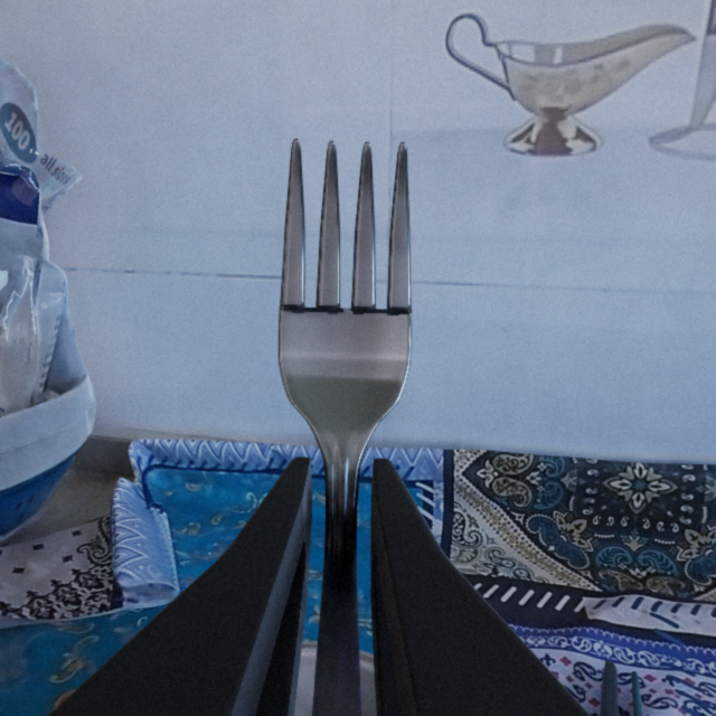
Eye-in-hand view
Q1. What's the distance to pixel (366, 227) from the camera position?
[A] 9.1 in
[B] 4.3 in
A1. [B]

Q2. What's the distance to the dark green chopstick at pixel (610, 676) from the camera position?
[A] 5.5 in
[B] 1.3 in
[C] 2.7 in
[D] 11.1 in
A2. [D]

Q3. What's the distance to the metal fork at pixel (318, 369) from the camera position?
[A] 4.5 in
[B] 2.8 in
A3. [A]

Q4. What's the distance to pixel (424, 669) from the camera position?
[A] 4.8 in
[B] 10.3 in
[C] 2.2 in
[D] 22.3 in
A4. [C]

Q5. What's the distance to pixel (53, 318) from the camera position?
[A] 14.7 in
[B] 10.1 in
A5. [A]

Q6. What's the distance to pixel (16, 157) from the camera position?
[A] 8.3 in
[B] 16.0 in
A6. [B]

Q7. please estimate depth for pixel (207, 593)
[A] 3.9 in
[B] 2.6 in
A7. [B]

